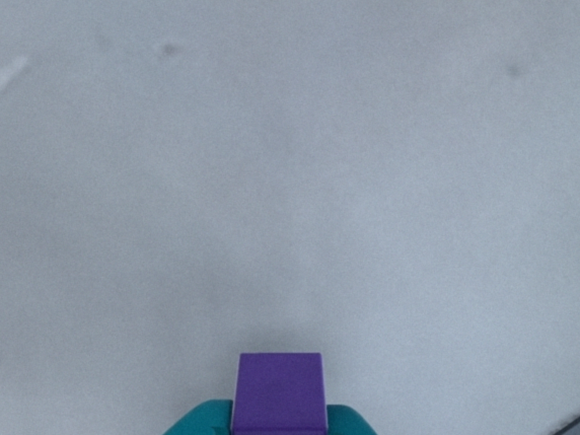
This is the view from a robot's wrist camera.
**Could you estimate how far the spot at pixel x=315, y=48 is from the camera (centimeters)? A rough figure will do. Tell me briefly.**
9 cm, roughly.

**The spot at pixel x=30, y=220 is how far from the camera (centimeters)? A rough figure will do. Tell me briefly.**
Depth: 11 cm.

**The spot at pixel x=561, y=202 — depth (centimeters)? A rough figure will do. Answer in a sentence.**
It's roughly 11 cm from the lens.

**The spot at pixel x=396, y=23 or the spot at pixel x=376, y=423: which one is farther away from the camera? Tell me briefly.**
The spot at pixel x=376, y=423, by depth.

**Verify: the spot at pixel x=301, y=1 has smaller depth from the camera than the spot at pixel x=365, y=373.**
yep

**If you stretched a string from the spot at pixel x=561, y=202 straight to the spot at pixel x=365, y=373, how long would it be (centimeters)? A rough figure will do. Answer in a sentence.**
The distance is about 5 cm.

